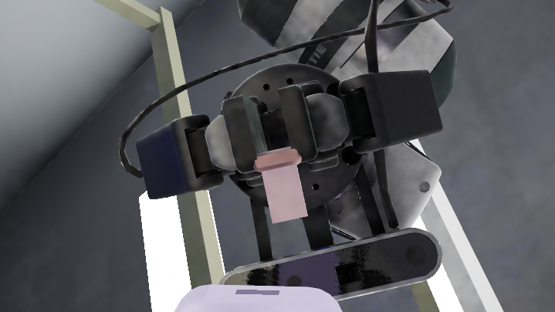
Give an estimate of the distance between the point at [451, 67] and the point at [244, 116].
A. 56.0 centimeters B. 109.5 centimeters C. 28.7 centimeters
C
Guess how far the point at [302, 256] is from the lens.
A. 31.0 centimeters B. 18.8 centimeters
A
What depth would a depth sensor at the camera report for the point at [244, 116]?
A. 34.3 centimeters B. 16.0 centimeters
B
